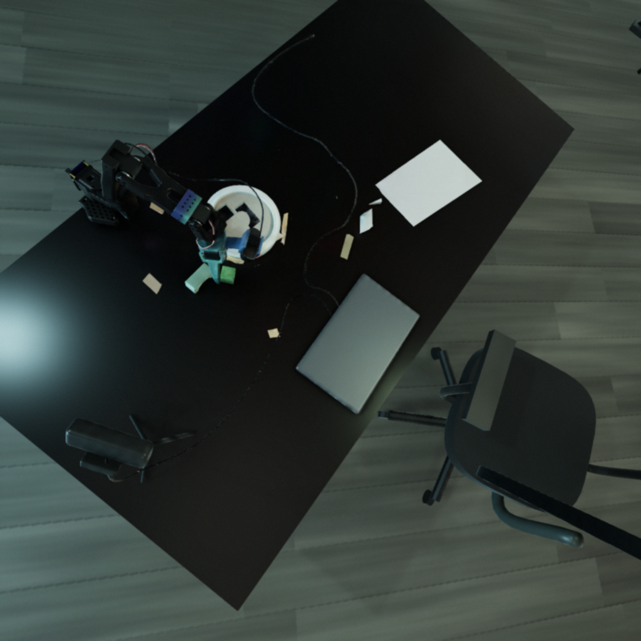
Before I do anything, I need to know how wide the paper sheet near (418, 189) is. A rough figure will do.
Approximately 0.16 m.
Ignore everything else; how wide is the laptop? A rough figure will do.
Approximately 0.17 m.
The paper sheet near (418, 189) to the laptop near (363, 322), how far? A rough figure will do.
Approximately 0.42 m.
